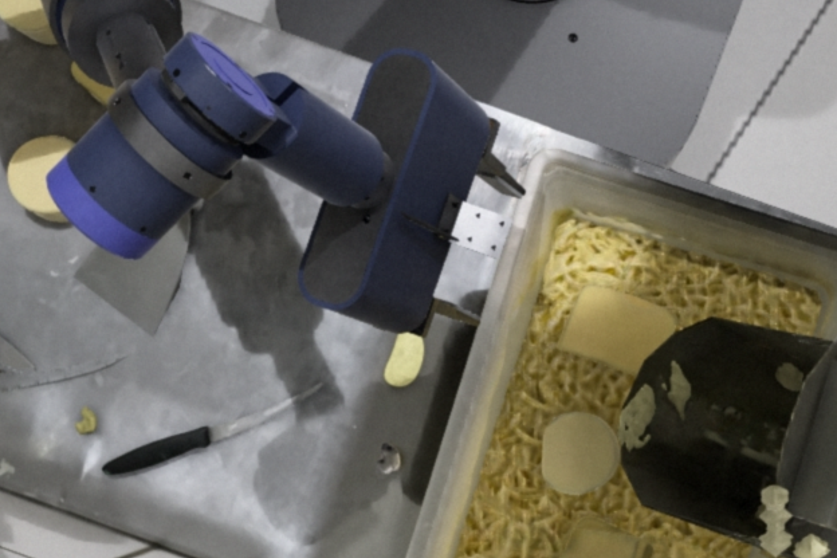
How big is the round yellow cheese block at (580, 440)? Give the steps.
True span ≈ 7.1 cm
Edge pixels: (580, 411), (580, 493)
Span in pixels = 493 - 411 = 82 px
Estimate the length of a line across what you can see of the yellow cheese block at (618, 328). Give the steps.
True span ≈ 6.7 cm
Edge pixels: (605, 366), (630, 295)
Span in pixels = sqrt((630 - 605)^2 + (366 - 295)^2) = 75 px
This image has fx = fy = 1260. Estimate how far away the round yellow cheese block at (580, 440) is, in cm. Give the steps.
Depth = focal length * true span / span in pixels = 1260 * 7.1 / 82 = 109.1 cm
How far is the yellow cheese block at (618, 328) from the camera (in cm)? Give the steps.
Depth = focal length * true span / span in pixels = 1260 * 6.7 / 75 = 112.6 cm
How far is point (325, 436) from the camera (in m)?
1.187
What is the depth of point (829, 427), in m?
0.756
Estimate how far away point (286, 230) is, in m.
1.188
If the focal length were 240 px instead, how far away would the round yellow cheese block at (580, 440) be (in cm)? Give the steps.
Depth = focal length * true span / span in pixels = 240 * 7.1 / 82 = 20.8 cm
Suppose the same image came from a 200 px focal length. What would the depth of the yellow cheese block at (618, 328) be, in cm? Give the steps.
Depth = focal length * true span / span in pixels = 200 * 6.7 / 75 = 17.9 cm
